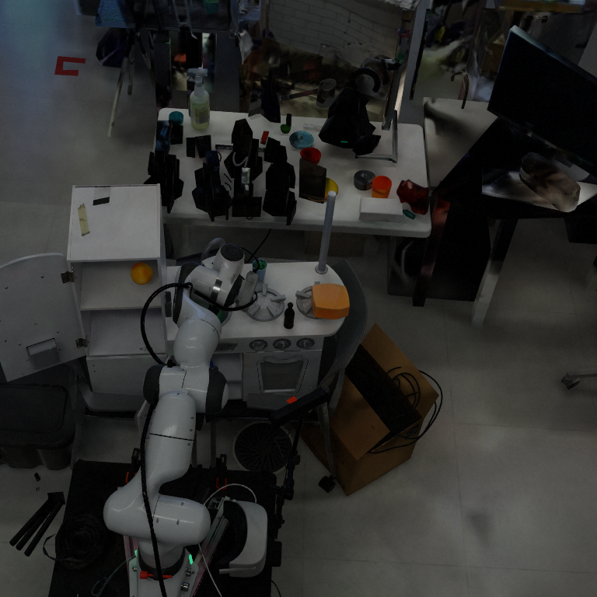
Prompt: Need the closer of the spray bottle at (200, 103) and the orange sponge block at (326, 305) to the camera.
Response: the orange sponge block

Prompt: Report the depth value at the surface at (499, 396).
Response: 3.81 m

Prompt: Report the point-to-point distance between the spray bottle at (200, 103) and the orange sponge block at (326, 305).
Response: 1.26 m

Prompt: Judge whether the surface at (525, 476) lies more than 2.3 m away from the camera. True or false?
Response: true

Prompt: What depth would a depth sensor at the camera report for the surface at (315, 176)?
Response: 3.56 m

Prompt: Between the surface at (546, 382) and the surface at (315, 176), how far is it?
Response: 1.33 m

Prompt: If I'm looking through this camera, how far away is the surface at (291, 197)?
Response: 3.50 m

